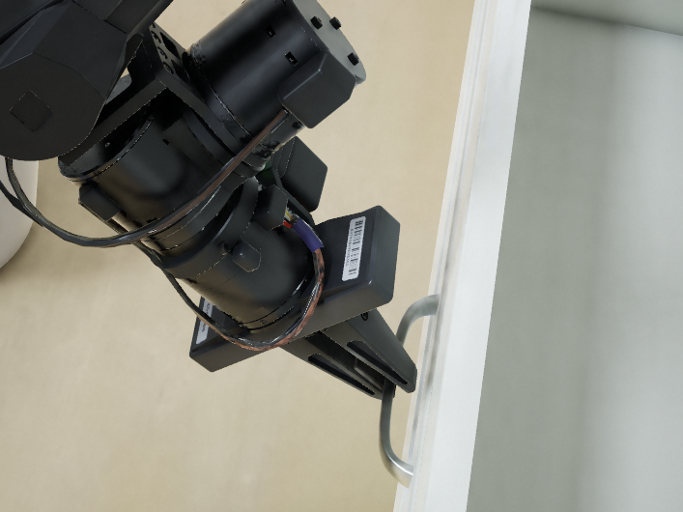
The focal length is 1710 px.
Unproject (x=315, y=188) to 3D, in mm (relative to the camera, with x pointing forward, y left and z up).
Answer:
(808, 12, 32)

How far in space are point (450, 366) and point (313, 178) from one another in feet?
0.425

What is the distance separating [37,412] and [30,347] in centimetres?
5.6

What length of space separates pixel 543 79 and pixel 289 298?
1.202 ft

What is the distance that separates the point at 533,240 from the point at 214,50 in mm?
333

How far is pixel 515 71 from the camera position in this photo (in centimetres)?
84.8

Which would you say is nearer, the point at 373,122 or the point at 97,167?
the point at 97,167

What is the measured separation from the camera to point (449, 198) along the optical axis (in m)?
0.968

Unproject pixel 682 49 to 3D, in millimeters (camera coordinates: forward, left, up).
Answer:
(1101, -220, 133)

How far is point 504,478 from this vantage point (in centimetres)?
88.2

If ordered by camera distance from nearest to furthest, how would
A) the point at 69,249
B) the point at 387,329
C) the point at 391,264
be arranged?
the point at 391,264, the point at 387,329, the point at 69,249

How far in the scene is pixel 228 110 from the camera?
0.701 metres

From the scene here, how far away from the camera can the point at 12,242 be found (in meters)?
1.279

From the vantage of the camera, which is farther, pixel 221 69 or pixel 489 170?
pixel 489 170

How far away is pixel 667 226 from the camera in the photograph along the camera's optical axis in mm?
1004

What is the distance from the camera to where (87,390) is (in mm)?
1230

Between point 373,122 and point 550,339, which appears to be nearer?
point 550,339

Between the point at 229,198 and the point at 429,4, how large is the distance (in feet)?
2.727

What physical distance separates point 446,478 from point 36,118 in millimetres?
218

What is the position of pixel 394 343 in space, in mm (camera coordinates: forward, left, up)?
(816, -25, -42)

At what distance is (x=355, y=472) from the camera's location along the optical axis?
1214mm

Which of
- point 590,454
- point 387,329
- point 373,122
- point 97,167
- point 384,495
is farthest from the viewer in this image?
point 373,122

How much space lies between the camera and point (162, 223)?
0.710 metres
